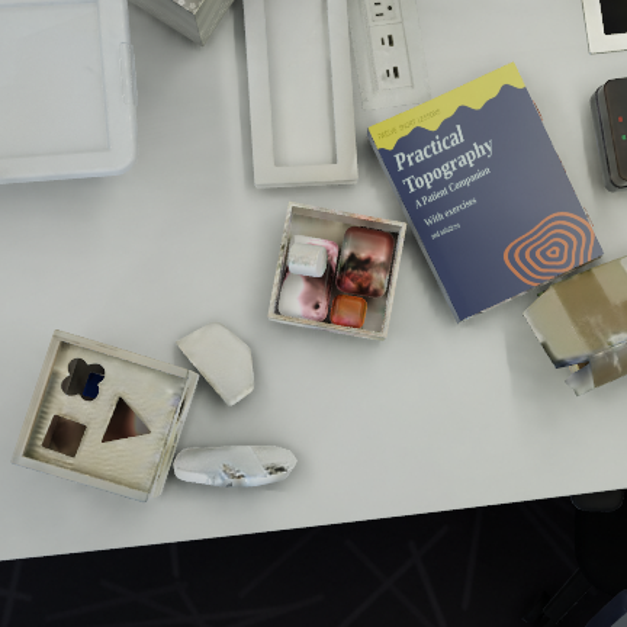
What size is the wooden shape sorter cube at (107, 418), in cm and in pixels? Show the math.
Physical span ≈ 16.3 cm
Edge pixels: (32, 395), (178, 440)
Apparent span = sqrt((178 - 32)^2 + (440 - 395)^2) = 153 px
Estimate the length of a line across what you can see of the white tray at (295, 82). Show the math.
Physical span ≈ 11.4 cm
Edge pixels: (249, 95), (352, 88)
Apparent span = sqrt((352 - 249)^2 + (95 - 88)^2) = 103 px
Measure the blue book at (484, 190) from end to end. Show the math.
Physical span ≈ 24.0 cm
Edge pixels: (439, 95), (532, 290)
Apparent span = sqrt((532 - 439)^2 + (290 - 95)^2) = 216 px
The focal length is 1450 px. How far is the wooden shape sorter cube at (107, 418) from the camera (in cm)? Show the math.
Depth = focal length * physical span / apparent span = 1450 * 16.3 / 153 = 154.5 cm
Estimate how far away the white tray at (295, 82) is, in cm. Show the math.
Depth = focal length * physical span / apparent span = 1450 * 11.4 / 103 = 160.5 cm
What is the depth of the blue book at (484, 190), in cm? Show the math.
Depth = focal length * physical span / apparent span = 1450 * 24.0 / 216 = 161.1 cm
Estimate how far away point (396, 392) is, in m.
1.628
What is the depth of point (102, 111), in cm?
149.0
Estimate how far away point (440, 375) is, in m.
1.637
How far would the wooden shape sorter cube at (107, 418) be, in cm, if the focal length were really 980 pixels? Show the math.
Depth = focal length * physical span / apparent span = 980 * 16.3 / 153 = 104.4 cm
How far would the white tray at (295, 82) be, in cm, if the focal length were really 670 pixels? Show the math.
Depth = focal length * physical span / apparent span = 670 * 11.4 / 103 = 74.2 cm
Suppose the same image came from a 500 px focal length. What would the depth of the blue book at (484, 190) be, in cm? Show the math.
Depth = focal length * physical span / apparent span = 500 * 24.0 / 216 = 55.6 cm
